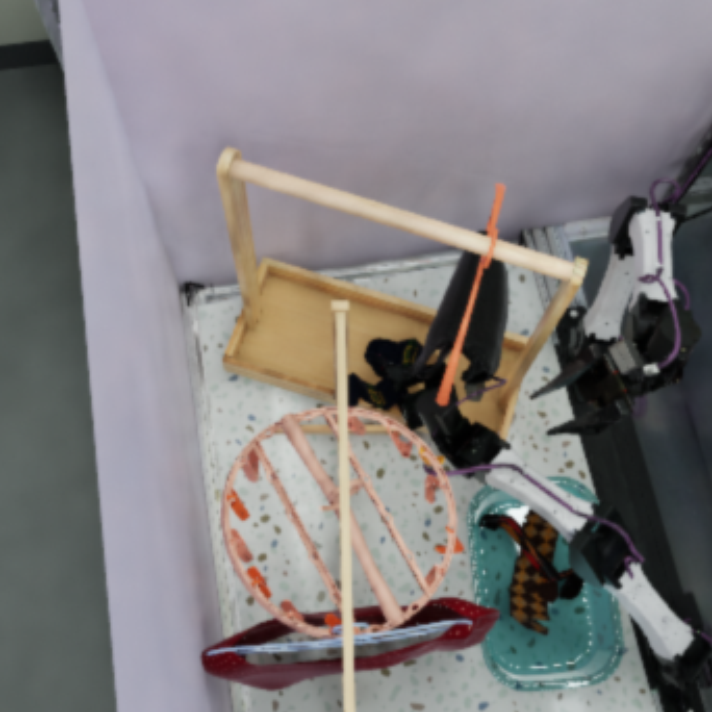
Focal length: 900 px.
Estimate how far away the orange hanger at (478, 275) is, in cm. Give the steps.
Actual size ≈ 36.7 cm
Edges: (443, 405), (503, 183)
Apparent size = √((503 − 443)² + (405 − 183)²) = 230 px
Distance = focal length × actual size / apparent size = 900 × 36.7 / 230 = 143.6 cm
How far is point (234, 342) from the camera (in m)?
1.734
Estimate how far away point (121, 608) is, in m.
0.757
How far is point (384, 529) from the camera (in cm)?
168.1
